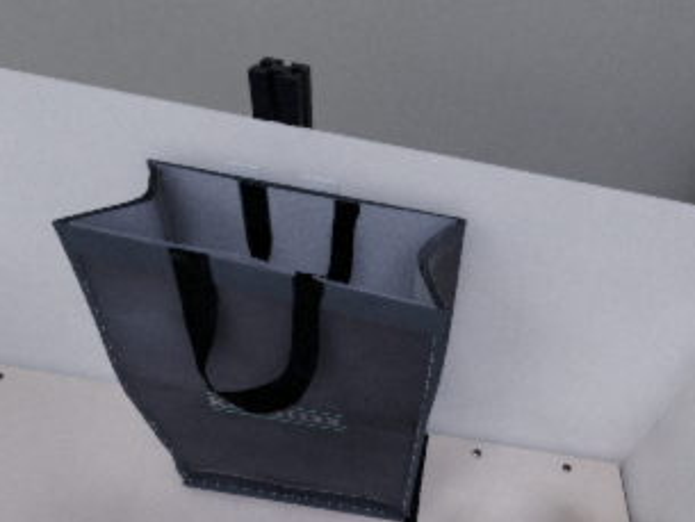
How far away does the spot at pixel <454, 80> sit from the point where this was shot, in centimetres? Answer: approx. 119 cm
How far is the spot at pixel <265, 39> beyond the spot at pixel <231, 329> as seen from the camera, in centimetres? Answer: approx. 86 cm
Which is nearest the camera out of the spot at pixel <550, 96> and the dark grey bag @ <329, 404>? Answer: the dark grey bag @ <329, 404>
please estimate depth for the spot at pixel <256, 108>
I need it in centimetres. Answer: approx. 44 cm
